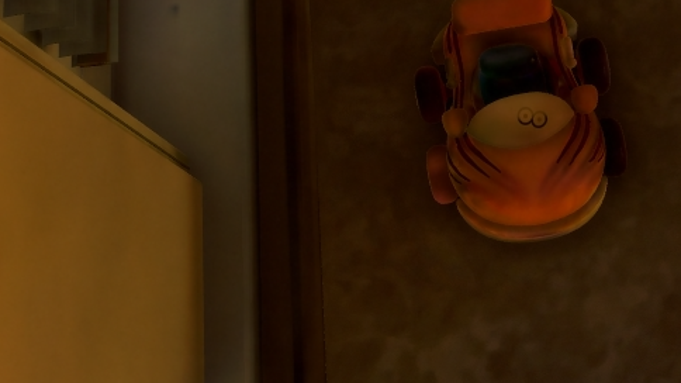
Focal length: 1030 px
I'm checking: the point at (400, 106) further than 30 cm from the camera?
[A] Yes
[B] No
[A] Yes
I'm checking: the orange toy near (498, 145) further than 20 cm from the camera?
[A] No
[B] Yes
[B] Yes
I'm checking: the point at (588, 127) further than 30 cm from the camera?
[A] Yes
[B] No
[A] Yes
I'm checking: the point at (574, 265) further than 24 cm from the camera?
[A] No
[B] Yes
[B] Yes
I'm checking: the point at (218, 137) further than 100 cm from the camera?
[A] No
[B] Yes
[A] No
